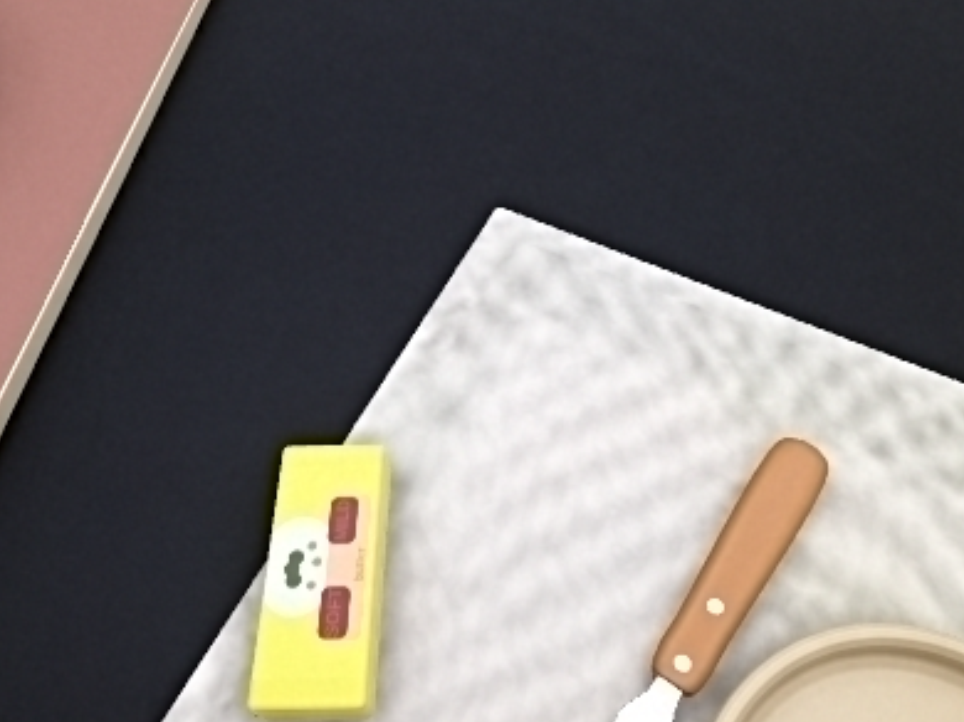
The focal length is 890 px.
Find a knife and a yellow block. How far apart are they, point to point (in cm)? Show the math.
Knife: at (762, 537), depth ≈ 28.0 cm
Yellow block: at (310, 611), depth ≈ 26.0 cm
Offset across the image ≈ 13.8 cm
Depth offset = 28.0 − 26.0 = 2.0 cm
Distance = √(offset across the image² + depth offset²) = √(13.8² + 2.0²) = 13.9 cm
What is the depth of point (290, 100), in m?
0.411
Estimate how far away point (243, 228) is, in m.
0.370
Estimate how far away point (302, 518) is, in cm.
27.6
